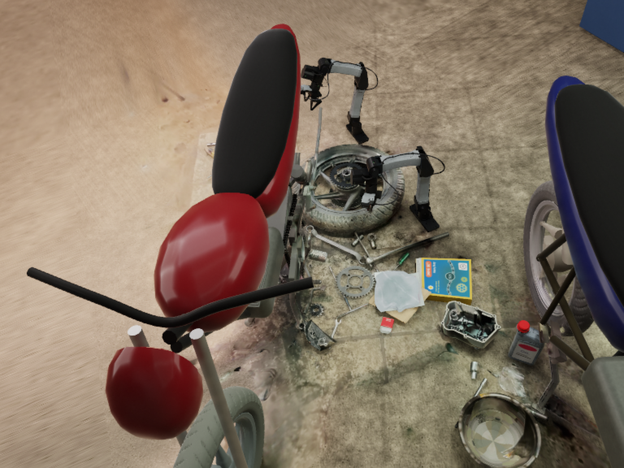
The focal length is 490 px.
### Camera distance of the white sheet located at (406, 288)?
230 centimetres

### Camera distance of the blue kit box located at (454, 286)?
228 centimetres

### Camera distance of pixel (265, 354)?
224 centimetres

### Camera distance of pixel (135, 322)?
243 centimetres

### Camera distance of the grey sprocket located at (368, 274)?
243 centimetres

